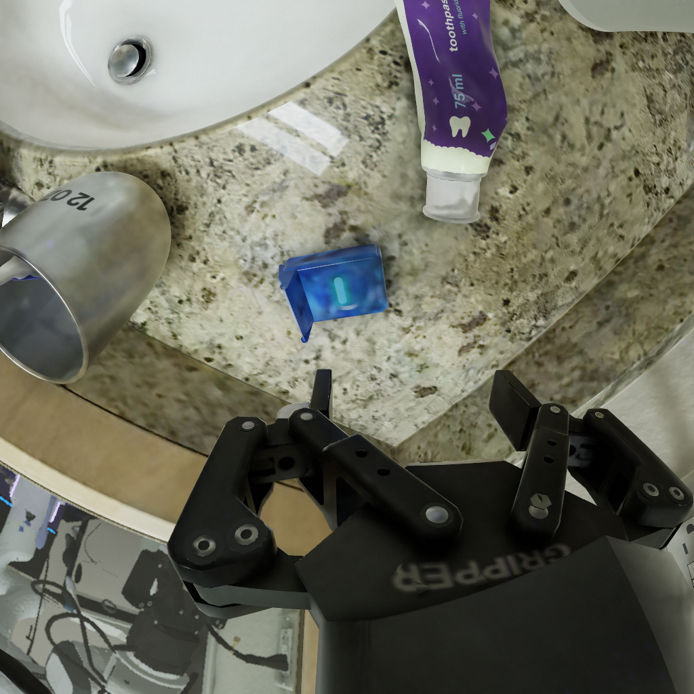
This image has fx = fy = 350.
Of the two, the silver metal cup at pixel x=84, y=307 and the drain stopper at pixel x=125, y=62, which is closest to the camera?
the silver metal cup
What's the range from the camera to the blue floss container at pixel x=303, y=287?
about 20.8 cm
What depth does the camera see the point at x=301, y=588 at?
about 6.2 cm
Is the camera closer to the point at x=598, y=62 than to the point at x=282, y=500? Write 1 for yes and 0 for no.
1
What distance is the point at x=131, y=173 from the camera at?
about 17.0 cm
